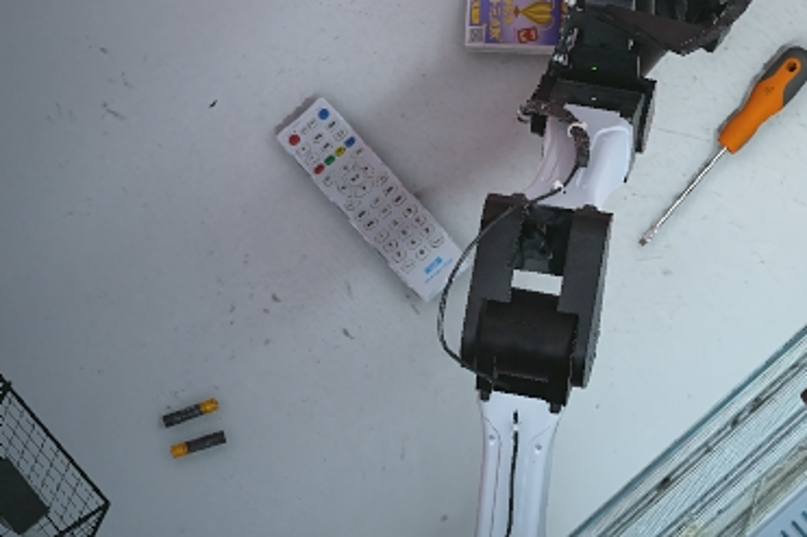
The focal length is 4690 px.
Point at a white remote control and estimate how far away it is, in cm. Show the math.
Position in the image: (320, 146)
Edges: (350, 220), (397, 178)
Span in the image = √((397 - 350)² + (220 - 178)²) = 63 px
True span ≈ 4.9 cm
Depth = focal length × true span / span in the image = 4690 × 4.9 / 63 = 364.8 cm
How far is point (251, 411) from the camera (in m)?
3.63
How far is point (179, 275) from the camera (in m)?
3.65
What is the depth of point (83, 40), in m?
3.70
